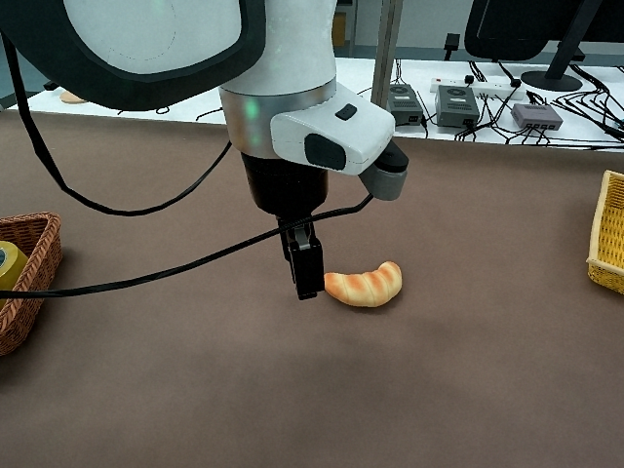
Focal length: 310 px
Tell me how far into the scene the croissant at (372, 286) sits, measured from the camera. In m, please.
0.449

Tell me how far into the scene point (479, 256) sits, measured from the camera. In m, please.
0.536

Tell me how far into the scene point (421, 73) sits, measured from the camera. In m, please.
1.226

